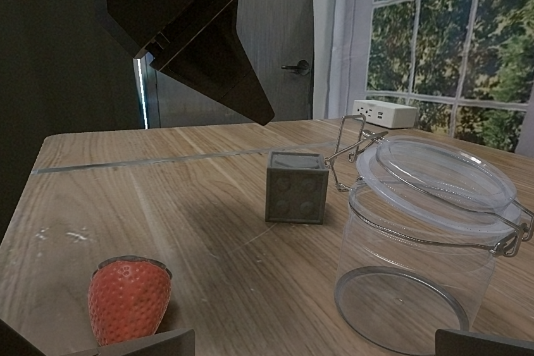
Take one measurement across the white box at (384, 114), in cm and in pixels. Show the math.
Physical span ~ 15.4 cm
Endpoints: (352, 109), (414, 120)
Span in pixels = sqrt((414 - 352)**2 + (120 - 109)**2) = 63 px
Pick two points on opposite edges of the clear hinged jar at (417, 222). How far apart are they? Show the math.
Physical span ~ 11.8 cm
Endpoints: (367, 339), (451, 145)
Span in pixels = sqrt((451 - 367)**2 + (339 - 145)**2) = 211 px
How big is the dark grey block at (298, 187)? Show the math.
Physical span ~ 5.4 cm
Endpoints: (266, 186), (326, 189)
Span in pixels = sqrt((326 - 266)**2 + (189 - 186)**2) = 60 px
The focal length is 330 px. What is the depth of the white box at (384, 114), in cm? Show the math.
Distance = focal length * physical span / span in pixels = 330 * 15.4 / 63 = 80.7 cm
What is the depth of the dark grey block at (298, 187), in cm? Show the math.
Distance = focal length * physical span / span in pixels = 330 * 5.4 / 60 = 29.7 cm
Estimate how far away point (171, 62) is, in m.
0.171
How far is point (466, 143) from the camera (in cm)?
64.6
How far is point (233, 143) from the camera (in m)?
0.577
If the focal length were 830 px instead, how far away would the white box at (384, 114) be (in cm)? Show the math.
Distance = focal length * physical span / span in pixels = 830 * 15.4 / 63 = 202.9 cm
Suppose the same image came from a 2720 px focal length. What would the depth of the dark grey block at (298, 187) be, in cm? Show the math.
Distance = focal length * physical span / span in pixels = 2720 * 5.4 / 60 = 244.8 cm
